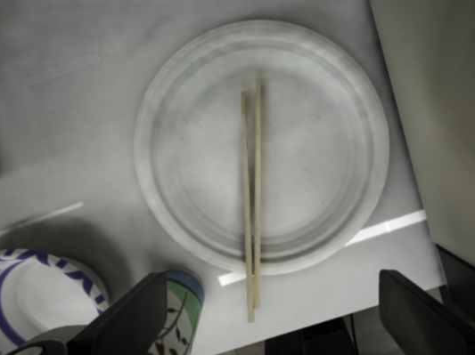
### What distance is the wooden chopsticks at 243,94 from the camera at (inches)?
7.8

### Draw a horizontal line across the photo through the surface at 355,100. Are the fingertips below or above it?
below

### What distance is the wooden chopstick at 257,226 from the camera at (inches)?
7.8

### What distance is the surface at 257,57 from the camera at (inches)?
7.4

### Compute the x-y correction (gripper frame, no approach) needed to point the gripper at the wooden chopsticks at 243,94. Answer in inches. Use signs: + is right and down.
(-1.0, -4.7)

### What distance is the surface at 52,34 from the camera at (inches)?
7.7

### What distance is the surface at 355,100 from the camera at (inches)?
7.3

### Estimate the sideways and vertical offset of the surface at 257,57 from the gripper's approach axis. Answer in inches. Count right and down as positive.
(-0.5, -5.9)

